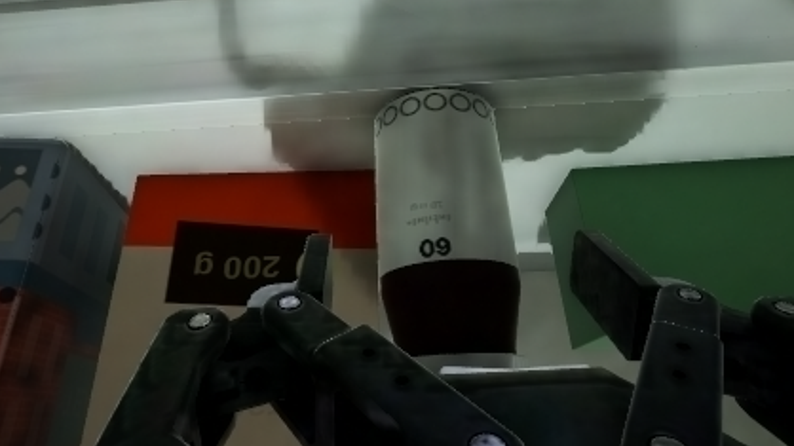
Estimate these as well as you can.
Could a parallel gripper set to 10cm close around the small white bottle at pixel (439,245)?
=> Yes.
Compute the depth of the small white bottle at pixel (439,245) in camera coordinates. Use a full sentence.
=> As far as I can tell, the small white bottle at pixel (439,245) is 15.7cm from the camera.
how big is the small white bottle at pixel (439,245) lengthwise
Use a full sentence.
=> The real-world length of the small white bottle at pixel (439,245) comes to approximately 9.1cm.
